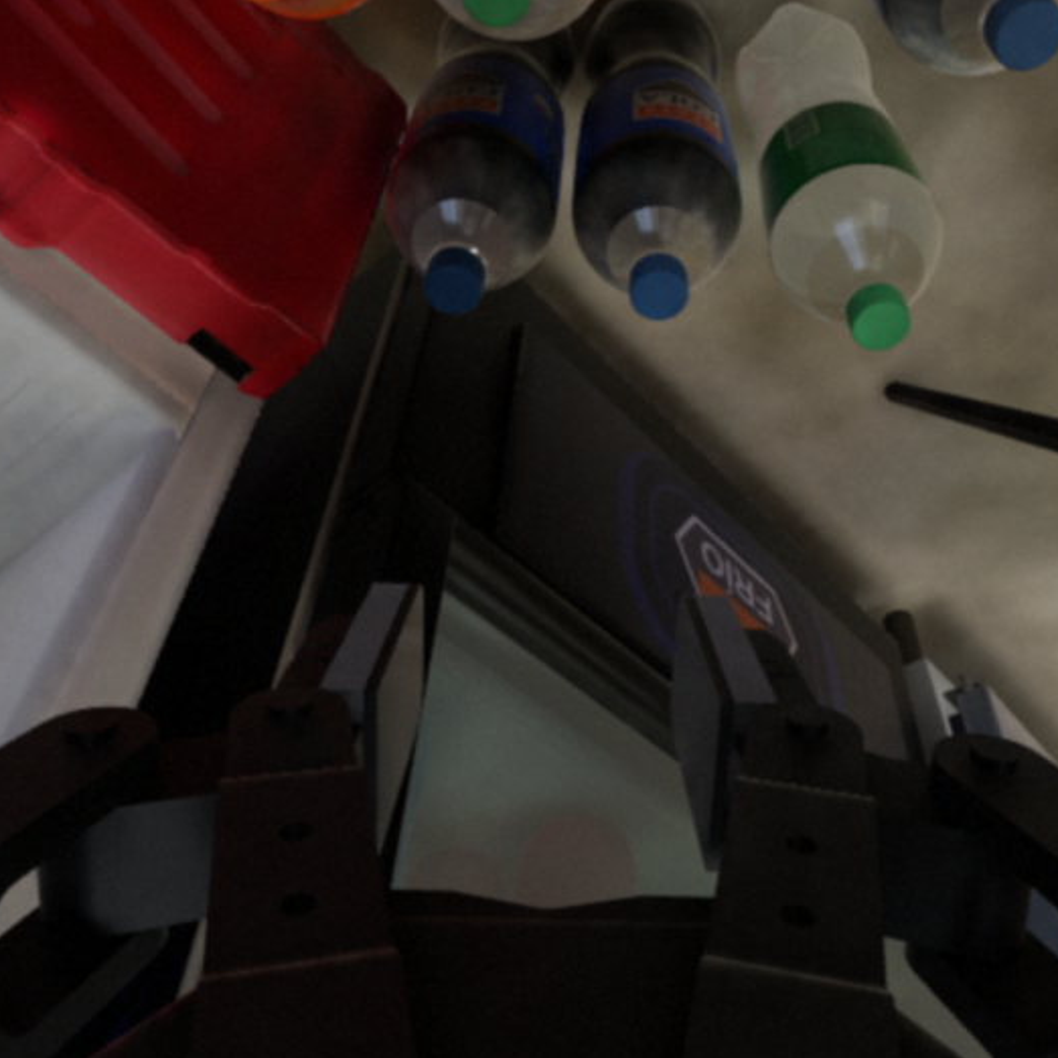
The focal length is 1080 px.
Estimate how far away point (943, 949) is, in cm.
11.0
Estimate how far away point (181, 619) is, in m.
0.63
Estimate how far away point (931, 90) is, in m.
0.81
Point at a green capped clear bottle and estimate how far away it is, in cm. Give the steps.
Location: (823, 159)
Edges: (758, 184), (901, 136)
Apparent span = √((901 − 758)² + (184 − 136)²) = 151 px
Physical span ≈ 8.3 cm
Distance = focal length × physical span / apparent span = 1080 × 8.3 / 151 = 59.4 cm
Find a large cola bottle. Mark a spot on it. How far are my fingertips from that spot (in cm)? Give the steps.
Where the fingertips would meet: at (548, 666), depth ≈ 15.5 cm
Large cola bottle: at (479, 144), depth ≈ 55.6 cm
Forward = object depth − fingertip depth = 55.6 − 15.5 = 40.1 cm
Right of the fingertips ≈ -5.2 cm
Down from the fingertips ≈ -19.5 cm
Distance = √(forward² + right² + down²) = √(40.1² + (-5.2)² + (-19.5)²) = 44.9 cm
